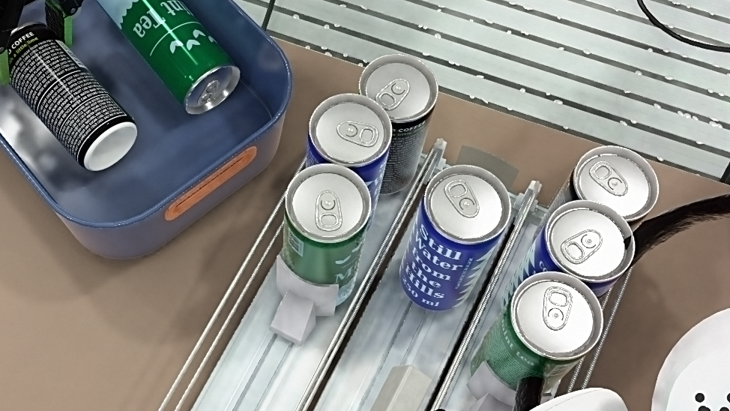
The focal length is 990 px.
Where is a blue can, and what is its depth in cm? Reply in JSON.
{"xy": [478, 212], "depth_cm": 59.7}
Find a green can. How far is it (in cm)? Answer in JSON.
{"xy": [135, 2], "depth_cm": 77.0}
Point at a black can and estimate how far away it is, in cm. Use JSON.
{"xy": [49, 95], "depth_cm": 73.2}
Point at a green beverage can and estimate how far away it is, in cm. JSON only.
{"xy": [558, 336], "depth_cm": 56.2}
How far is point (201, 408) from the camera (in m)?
0.678
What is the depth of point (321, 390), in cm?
69.3
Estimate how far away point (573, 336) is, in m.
0.562
